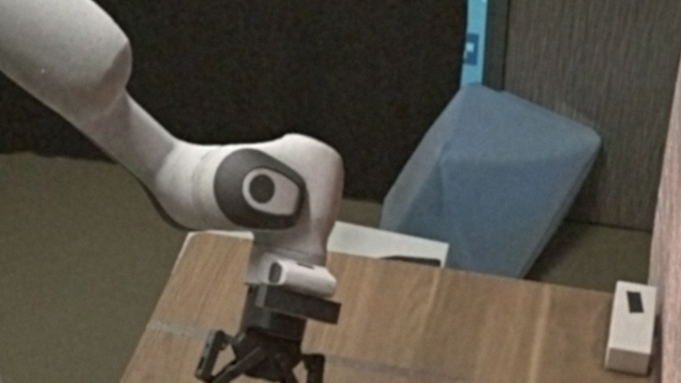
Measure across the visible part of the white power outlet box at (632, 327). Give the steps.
Physical span ≈ 6.2 cm
Opposite edges: (610, 324), (653, 331)
Span in the image = √((653 − 610)² + (331 − 324)²) = 44 px
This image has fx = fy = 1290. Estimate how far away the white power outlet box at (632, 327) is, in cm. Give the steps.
Depth = focal length × physical span / span in the image = 1290 × 6.2 / 44 = 181.8 cm
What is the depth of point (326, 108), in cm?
322.2
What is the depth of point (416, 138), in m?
3.233
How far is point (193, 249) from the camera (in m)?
1.989
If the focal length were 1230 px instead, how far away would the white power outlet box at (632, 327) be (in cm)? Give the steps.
Depth = focal length × physical span / span in the image = 1230 × 6.2 / 44 = 173.3 cm
